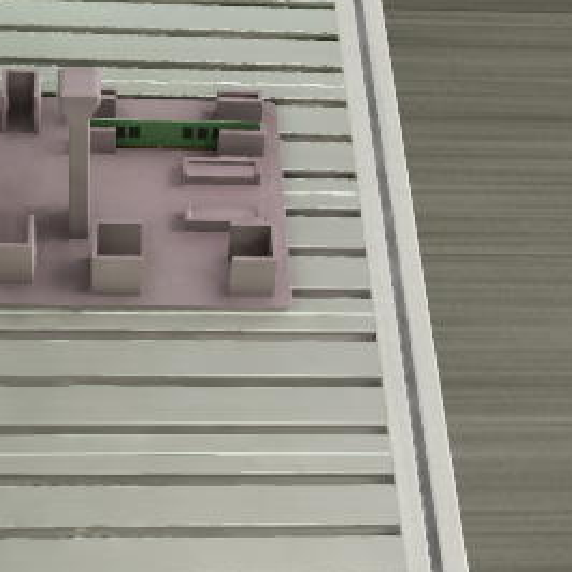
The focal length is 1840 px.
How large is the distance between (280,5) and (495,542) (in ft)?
2.76

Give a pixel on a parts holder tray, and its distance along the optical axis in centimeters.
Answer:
(175, 241), 130.5 centimeters

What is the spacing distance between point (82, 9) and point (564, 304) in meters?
1.07

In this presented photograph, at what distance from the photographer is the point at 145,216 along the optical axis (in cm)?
131.9

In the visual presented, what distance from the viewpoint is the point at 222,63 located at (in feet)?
4.74

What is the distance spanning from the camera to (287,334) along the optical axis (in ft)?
4.16

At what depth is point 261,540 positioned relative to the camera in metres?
1.15

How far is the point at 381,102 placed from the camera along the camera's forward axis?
4.685ft

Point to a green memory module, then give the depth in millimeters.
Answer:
[190,140], 1361 millimeters

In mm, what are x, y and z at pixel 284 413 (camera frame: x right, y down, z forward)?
(-1, 84, 1218)

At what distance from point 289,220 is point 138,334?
0.15 metres

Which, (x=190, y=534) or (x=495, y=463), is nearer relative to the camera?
(x=190, y=534)

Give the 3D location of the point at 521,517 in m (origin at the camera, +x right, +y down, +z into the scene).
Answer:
(0.273, 0.268, 2.145)

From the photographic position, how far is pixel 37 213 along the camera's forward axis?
51.65 inches

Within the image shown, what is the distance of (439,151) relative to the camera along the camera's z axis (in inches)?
100.04

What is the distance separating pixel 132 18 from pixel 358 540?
0.52 m

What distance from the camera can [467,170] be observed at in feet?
8.27
